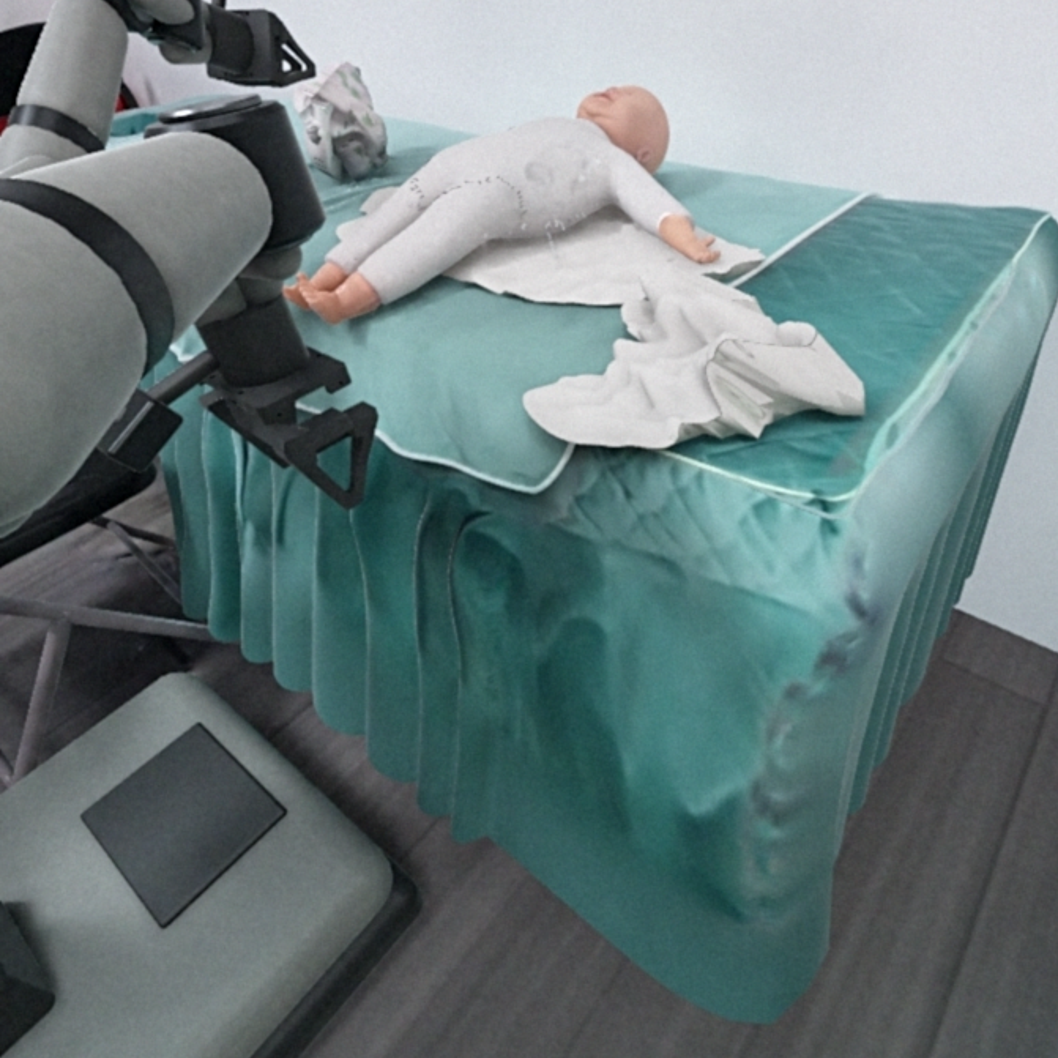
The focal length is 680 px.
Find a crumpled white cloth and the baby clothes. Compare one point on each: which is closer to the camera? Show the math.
Crumpled white cloth: pixel (689, 361), depth: about 50.3 cm
Baby clothes: pixel (324, 109), depth: about 88.7 cm
Compare the depths: 50.3 < 88.7
Closer: crumpled white cloth
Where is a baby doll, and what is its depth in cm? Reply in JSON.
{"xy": [620, 120], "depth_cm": 76.5}
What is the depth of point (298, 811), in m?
0.780
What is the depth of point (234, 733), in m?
0.864
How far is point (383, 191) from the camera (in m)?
0.903
